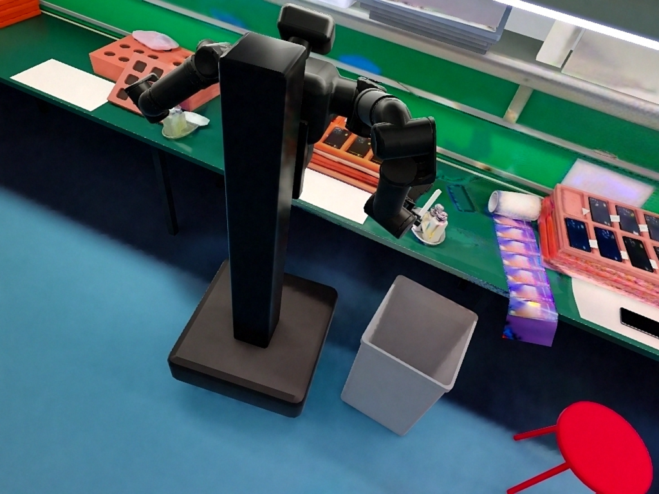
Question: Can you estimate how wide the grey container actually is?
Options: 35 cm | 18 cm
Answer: 35 cm

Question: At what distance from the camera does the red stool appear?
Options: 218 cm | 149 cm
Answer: 149 cm

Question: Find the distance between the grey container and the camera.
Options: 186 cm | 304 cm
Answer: 186 cm

